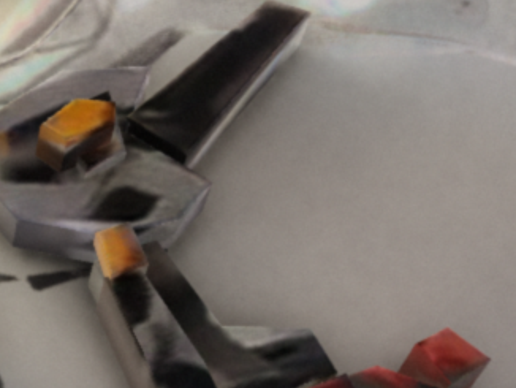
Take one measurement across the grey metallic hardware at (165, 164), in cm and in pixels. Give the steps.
Physical size ≈ 7.4 cm
Opposite edges: (131, 66), (188, 227)
Size in the image = √((188 − 131)² + (227 − 66)²) = 171 px
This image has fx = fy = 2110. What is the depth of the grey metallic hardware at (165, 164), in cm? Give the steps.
Depth = focal length × physical size ÷ size in the image = 2110 × 7.4 ÷ 171 = 91.3 cm
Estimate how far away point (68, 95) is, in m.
0.91
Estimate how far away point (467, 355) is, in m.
0.85
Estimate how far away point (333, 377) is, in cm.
86.6
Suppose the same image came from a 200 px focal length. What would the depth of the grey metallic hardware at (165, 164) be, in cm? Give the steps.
Depth = focal length × physical size ÷ size in the image = 200 × 7.4 ÷ 171 = 8.7 cm
